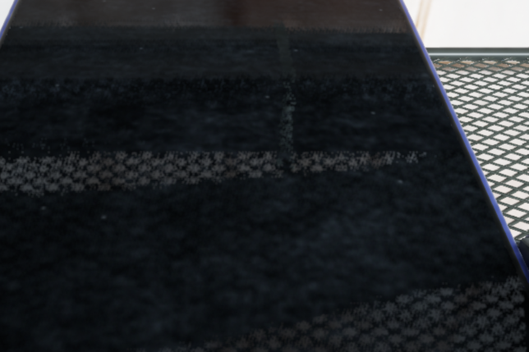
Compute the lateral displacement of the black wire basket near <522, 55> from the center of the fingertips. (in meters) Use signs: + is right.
+0.087
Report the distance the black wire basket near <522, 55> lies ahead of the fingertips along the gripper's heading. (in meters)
0.117
